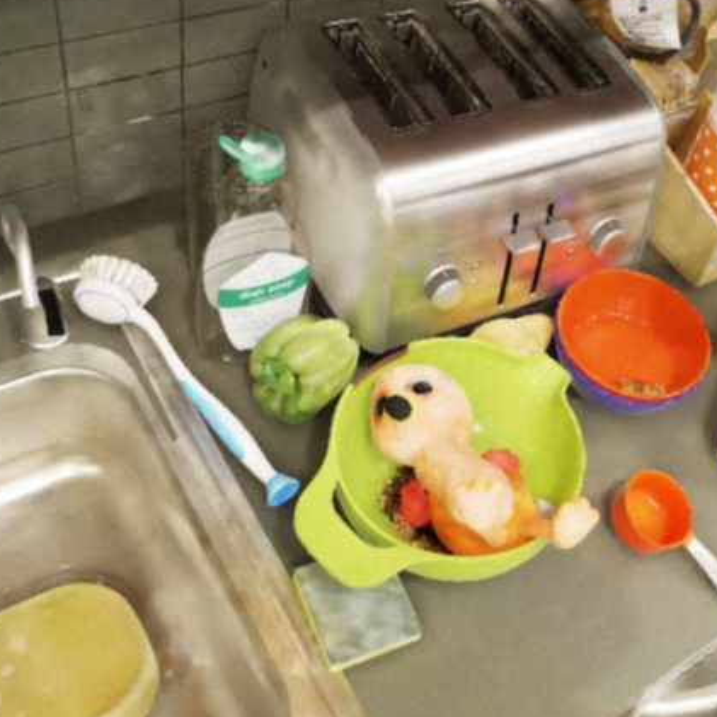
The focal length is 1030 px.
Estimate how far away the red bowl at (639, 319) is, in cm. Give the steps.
Actual size ≈ 14.1 cm
Edges: (561, 299), (705, 371)
Size in pixels = √((705 - 561)² + (371 - 299)²) = 161 px
Distance from the camera = focal length · actual size / size in pixels = 1030 · 14.1 / 161 = 90.2 cm
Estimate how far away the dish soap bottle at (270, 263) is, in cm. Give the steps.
Actual size ≈ 8.7 cm
Edges: (199, 263), (311, 263)
Size in pixels = 311 - 199 = 112 px
Distance from the camera = focal length · actual size / size in pixels = 1030 · 8.7 / 112 = 80.0 cm
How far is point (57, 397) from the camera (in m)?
0.848
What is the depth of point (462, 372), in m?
0.840
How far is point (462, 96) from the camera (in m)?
0.855
